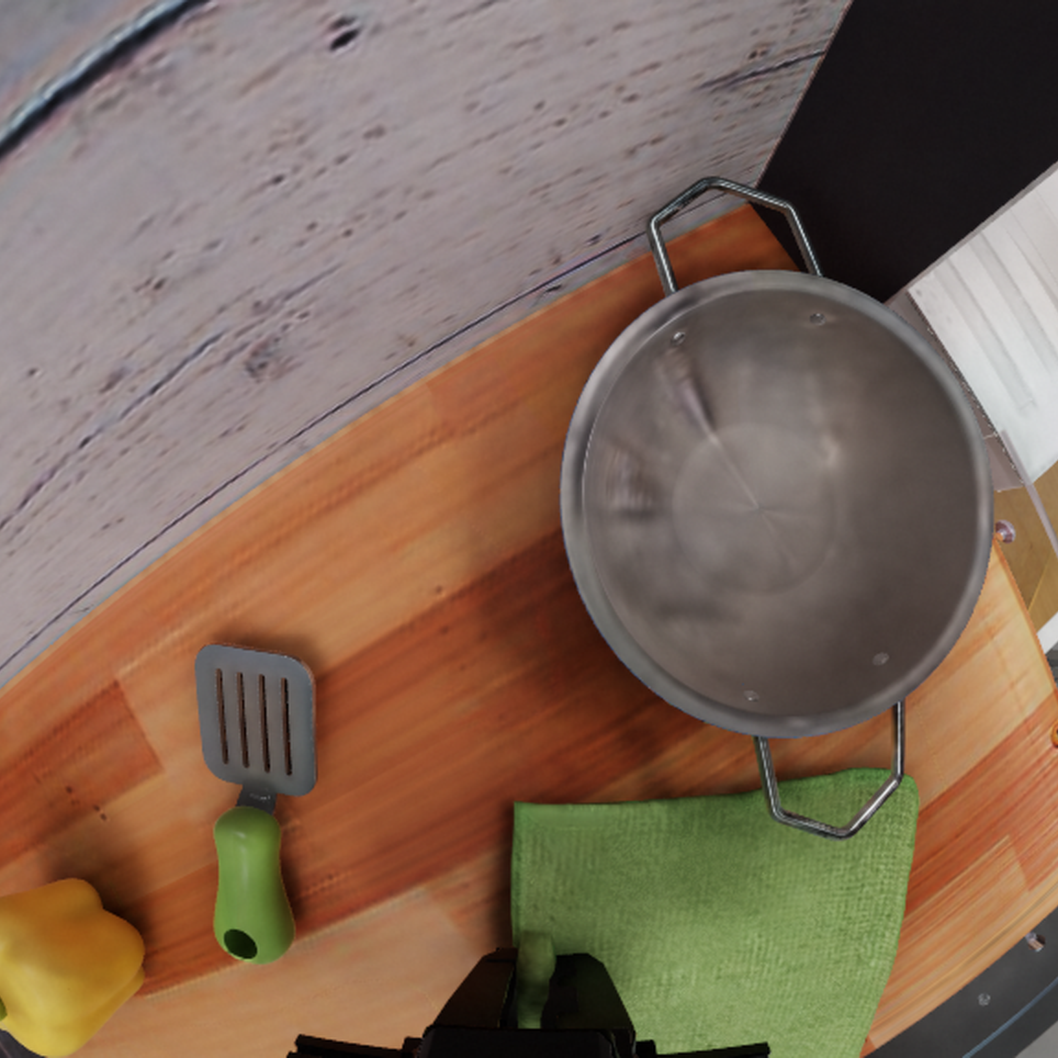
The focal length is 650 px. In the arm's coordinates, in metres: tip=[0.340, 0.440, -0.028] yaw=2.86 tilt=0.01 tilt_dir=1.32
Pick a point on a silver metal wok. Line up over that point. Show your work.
Silver metal wok: at (807, 496)
Going straight down, the gripper lands at: (538, 964)
Error right in the image: about 0.066 m
Error up in the image: about 0.125 m
Image right, in the arm's axes = (cos(yaw), sin(yaw)) = (cos(2.86), sin(2.86)) = (-0.961, 0.278)
Image up, in the arm's axes = (-sin(yaw), cos(yaw)) = (-0.278, -0.961)
Move = error right * image right + error up * image up = 0.066 * (-0.961, 0.278) + 0.125 * (-0.278, -0.961) = (-0.098, -0.102) m
Target = tip + move = (0.340, 0.440) + (-0.098, -0.102) = (0.242, 0.338) m
Length of the move = sqrt((-0.098)^2 + (-0.102)^2) = 0.141 m
Lined up already (within 0.02 m)? 0.141 >= 0.02, so no
